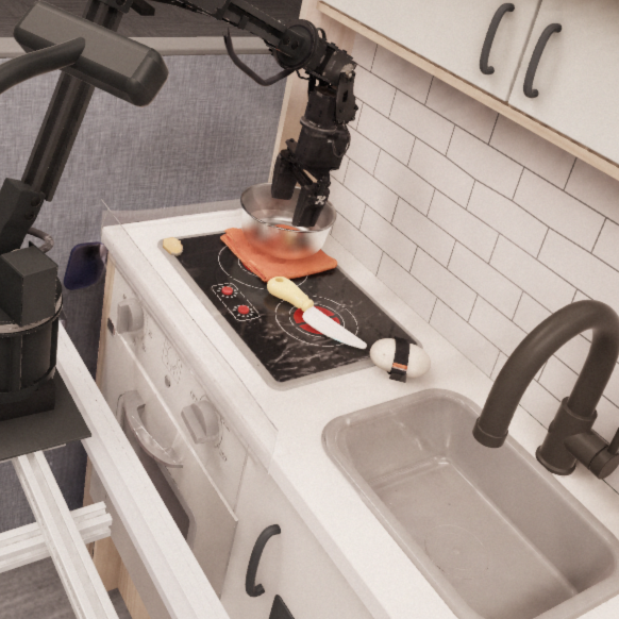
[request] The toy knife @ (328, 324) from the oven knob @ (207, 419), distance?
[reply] around 166 millimetres
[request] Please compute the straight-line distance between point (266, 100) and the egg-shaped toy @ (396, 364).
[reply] around 453 millimetres
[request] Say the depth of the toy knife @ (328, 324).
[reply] around 890 millimetres
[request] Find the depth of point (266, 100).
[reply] around 1103 millimetres
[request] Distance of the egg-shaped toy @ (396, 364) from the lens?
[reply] around 838 millimetres
